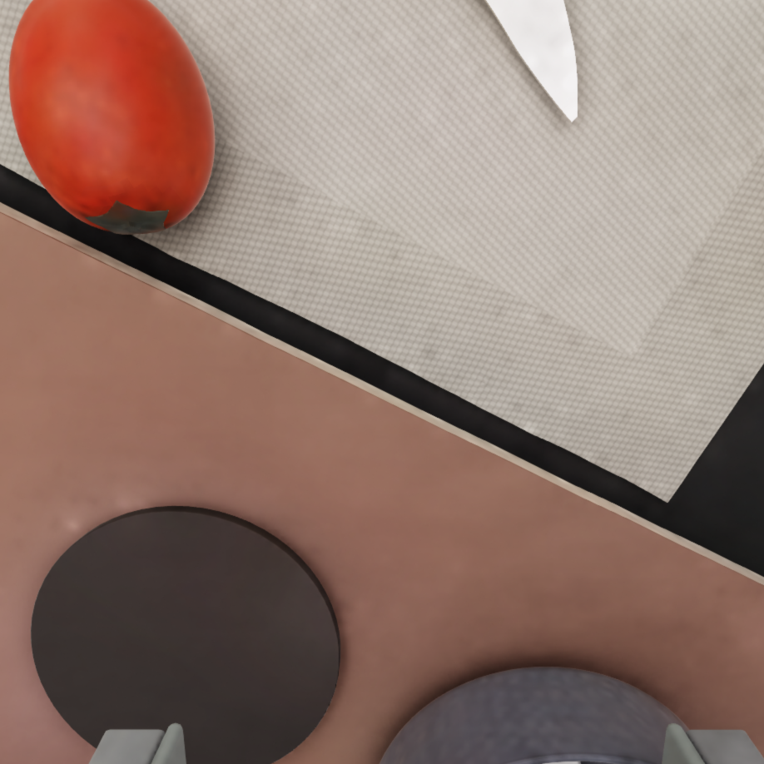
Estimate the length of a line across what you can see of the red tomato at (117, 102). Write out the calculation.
True size: about 4.9 cm
Endpoints: (18, 136), (201, 75)
Apparent size = sqrt((201 - 18)^2 + (136 - 75)^2) = 193 px
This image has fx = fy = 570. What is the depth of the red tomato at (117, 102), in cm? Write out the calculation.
Depth = focal length * true size / apparent size = 570 * 4.9 / 193 = 14.5 cm
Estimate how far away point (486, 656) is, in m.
0.188
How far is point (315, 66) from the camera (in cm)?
18.4
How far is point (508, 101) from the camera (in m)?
0.186
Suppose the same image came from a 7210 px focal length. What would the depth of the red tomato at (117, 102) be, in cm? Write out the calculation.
Depth = focal length * true size / apparent size = 7210 * 4.9 / 193 = 183.1 cm
